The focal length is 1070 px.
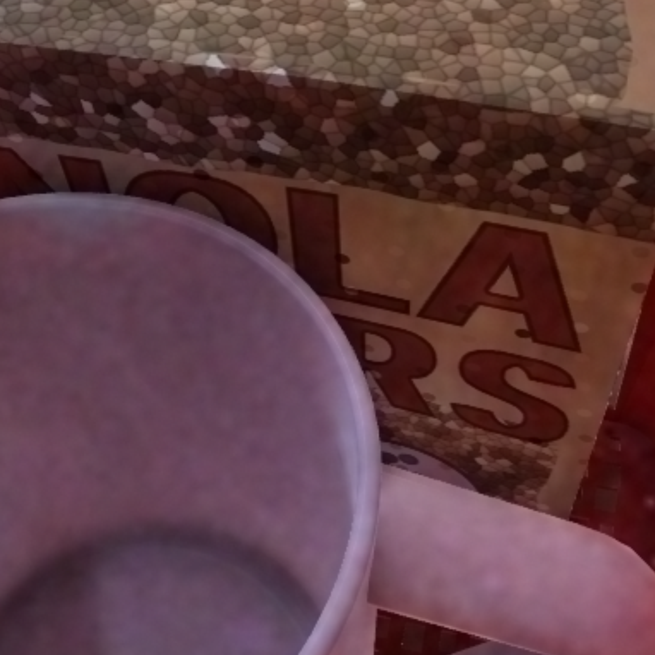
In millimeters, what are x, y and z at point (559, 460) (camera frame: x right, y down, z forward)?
(36, 21, 170)

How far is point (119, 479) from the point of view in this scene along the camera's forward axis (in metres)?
0.194

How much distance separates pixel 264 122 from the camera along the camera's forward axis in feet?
0.404

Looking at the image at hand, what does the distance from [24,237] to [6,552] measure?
0.077 m

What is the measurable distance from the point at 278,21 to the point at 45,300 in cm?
5.7

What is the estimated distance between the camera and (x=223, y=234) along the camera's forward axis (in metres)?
0.133

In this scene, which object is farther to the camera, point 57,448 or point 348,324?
point 57,448

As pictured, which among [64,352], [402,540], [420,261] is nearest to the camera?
[402,540]

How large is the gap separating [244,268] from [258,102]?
23 millimetres

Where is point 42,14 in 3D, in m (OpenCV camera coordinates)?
(-0.034, -0.037, 0.123)

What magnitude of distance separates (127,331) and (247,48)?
5.6 cm

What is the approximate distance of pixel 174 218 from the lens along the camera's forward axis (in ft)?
0.443

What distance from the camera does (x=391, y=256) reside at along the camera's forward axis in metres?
0.139

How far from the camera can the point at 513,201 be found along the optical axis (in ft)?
0.406

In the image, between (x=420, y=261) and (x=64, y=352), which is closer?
(x=420, y=261)

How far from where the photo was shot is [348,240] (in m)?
0.139

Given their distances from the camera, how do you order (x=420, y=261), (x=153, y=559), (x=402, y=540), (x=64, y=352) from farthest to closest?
(x=153, y=559)
(x=64, y=352)
(x=420, y=261)
(x=402, y=540)

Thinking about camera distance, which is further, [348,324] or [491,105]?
[348,324]

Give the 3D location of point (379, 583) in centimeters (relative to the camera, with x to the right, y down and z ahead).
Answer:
(0.5, 2.6, 11.3)

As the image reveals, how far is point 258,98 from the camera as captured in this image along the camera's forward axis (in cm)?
12.0

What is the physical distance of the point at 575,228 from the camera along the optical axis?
0.410 feet

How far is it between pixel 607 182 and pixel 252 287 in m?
0.046

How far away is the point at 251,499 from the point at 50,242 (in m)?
0.067
